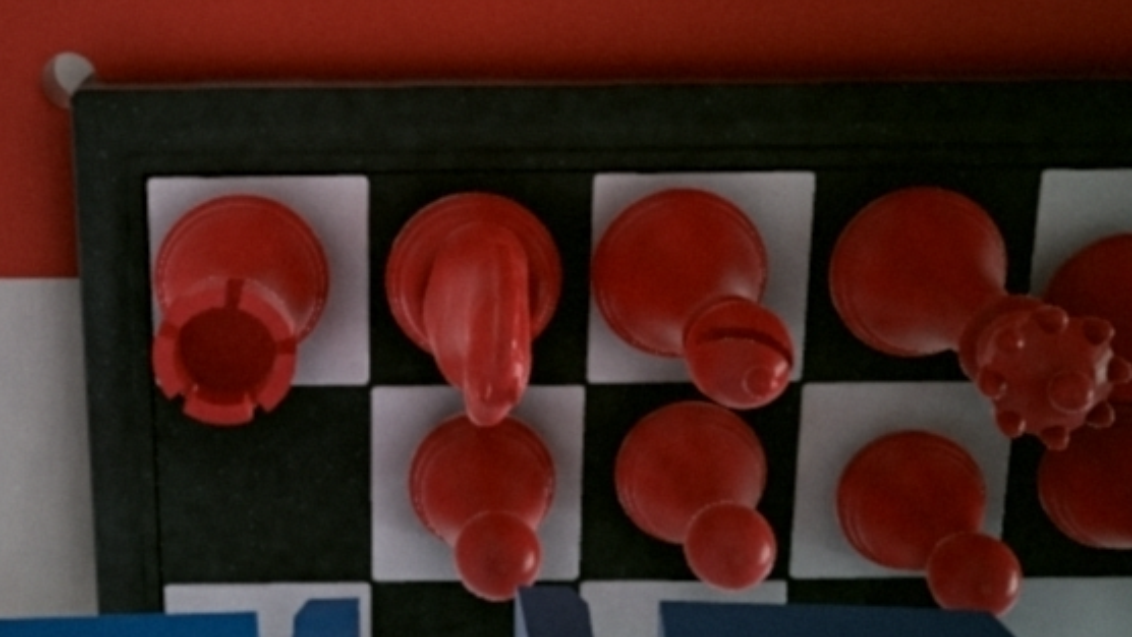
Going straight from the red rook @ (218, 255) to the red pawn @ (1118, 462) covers 8.9 cm.
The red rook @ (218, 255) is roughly 1.6 cm across.
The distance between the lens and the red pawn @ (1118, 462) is 15.4 cm.
